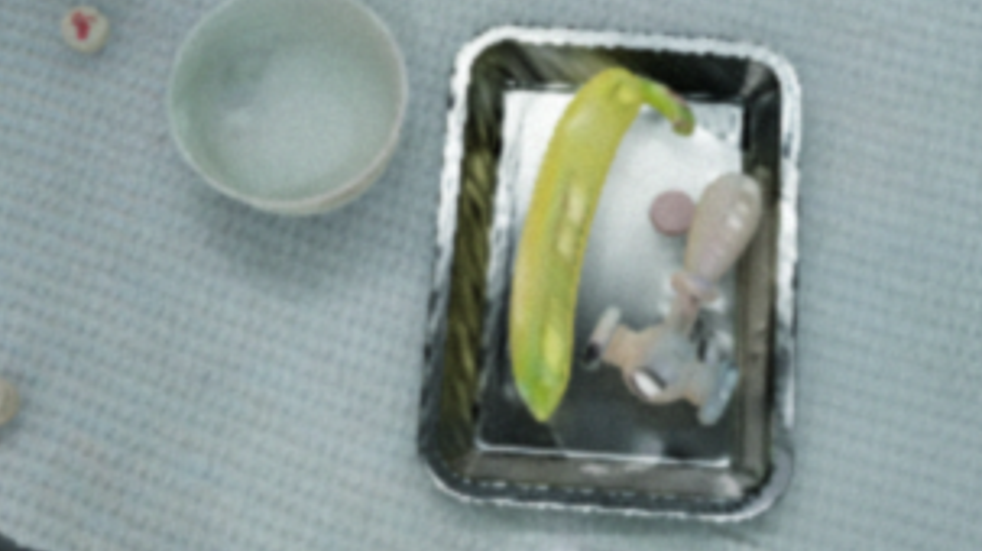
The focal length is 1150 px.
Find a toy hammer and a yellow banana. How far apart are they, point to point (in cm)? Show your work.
Toy hammer: at (717, 222), depth ~ 58.4 cm
Yellow banana: at (542, 364), depth ~ 57.3 cm
Offset in the image plane ~ 11.5 cm
Depth offset = 58.4 - 57.3 = 1.1 cm
Total distance = sqrt(offset in the image plane**2 + depth offset**2) = sqrt(11.5**2 + 1.1**2) = 11.6 cm
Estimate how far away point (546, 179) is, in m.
0.593
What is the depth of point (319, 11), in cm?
59.9
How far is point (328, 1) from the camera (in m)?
0.589
